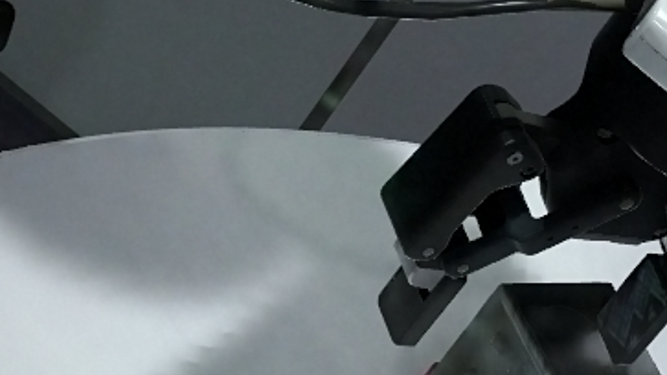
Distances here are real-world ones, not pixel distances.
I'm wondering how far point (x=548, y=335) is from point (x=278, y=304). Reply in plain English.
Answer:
The distance of point (x=278, y=304) from point (x=548, y=335) is about 0.15 metres.
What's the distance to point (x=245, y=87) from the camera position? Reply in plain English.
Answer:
Judging by eye, point (x=245, y=87) is 2.81 metres from the camera.
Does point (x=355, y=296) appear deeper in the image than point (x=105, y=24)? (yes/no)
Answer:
no
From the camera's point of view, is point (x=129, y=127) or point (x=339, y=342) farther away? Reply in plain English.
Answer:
For point (x=339, y=342) versus point (x=129, y=127), the deeper object is point (x=129, y=127).
